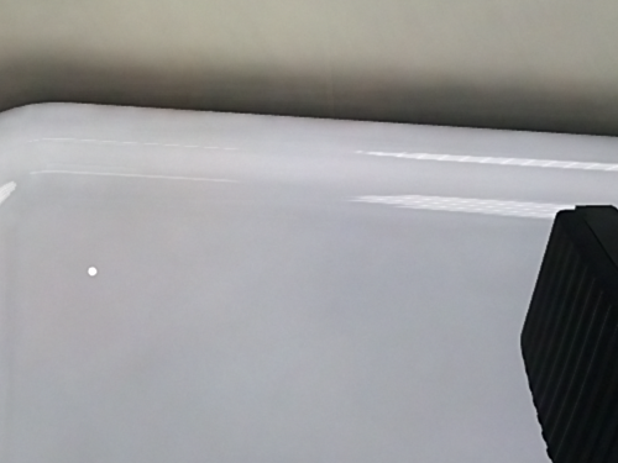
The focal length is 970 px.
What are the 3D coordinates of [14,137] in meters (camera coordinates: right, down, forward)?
(-0.061, -0.019, 0.195)

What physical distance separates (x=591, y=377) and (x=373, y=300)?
12.1cm

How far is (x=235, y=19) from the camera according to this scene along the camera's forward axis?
21.1 cm

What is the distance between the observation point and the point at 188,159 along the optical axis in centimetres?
20.4

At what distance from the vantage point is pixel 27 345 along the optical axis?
0.21m

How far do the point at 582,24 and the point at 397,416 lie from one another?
0.10 meters

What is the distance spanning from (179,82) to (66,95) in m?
0.03

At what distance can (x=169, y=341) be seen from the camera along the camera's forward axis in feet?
0.70

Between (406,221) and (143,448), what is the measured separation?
77mm

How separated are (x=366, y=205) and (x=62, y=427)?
0.08 m

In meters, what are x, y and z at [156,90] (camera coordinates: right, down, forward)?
(-0.034, -0.031, 0.211)

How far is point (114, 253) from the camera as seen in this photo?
0.689 ft

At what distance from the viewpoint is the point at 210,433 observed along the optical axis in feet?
0.71

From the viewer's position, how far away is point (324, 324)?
21.8 cm

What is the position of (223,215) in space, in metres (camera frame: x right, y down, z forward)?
(-0.019, -0.004, 0.212)

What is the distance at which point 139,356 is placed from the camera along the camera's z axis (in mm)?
213

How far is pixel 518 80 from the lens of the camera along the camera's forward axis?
0.724 ft
